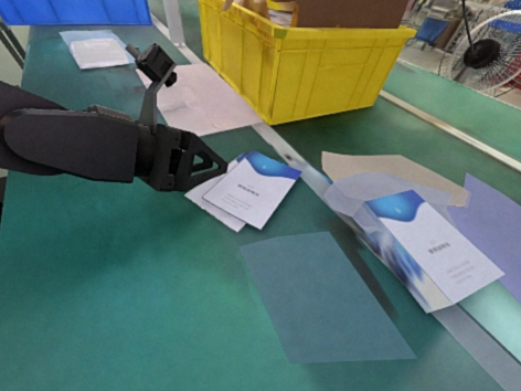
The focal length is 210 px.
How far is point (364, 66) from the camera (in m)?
0.459
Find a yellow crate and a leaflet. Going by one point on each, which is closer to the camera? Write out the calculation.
Yellow crate: at (283, 80), depth: about 39.3 cm
Leaflet: at (243, 200), depth: about 30.1 cm
Depths: 30.1 < 39.3
Answer: leaflet
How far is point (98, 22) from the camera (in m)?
0.774
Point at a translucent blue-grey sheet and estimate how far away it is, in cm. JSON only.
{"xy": [327, 293], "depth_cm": 23.4}
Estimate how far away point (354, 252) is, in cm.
27.6
